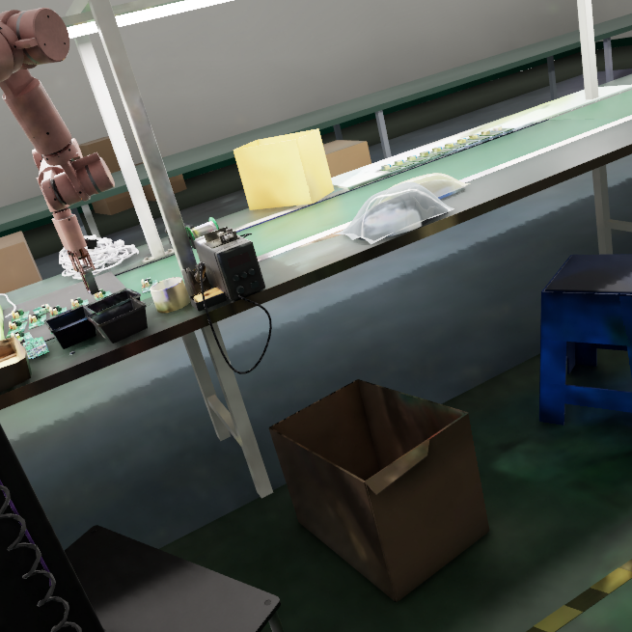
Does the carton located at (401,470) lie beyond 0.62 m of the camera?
Yes.

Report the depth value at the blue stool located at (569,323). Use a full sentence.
The camera's distance to the blue stool located at (569,323) comes out to 1.80 m.

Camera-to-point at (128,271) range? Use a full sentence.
Along the camera's viewing axis, the point at (128,271) is 2.02 m out.

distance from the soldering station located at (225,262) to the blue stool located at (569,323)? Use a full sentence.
Going straight from the soldering station located at (225,262) to the blue stool located at (569,323) covers 0.98 m.

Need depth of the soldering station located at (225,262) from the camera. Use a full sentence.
The depth at the soldering station located at (225,262) is 1.47 m.

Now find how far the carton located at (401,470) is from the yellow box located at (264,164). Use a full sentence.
As the crow flies, the yellow box located at (264,164) to the carton located at (401,470) is 1.28 m.

